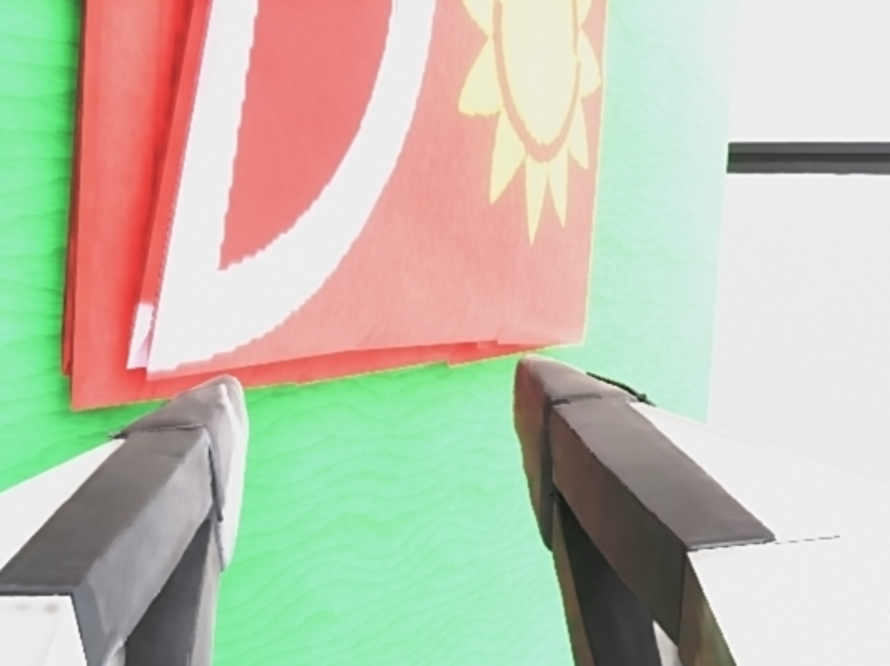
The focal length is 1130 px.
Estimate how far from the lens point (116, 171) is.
18.3 centimeters
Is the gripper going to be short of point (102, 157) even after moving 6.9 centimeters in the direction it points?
no
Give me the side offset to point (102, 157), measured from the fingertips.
left 4.3 centimeters
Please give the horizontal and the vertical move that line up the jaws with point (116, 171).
left 4.2 centimeters, up 2.0 centimeters
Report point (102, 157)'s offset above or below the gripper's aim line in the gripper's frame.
up 2.3 centimeters
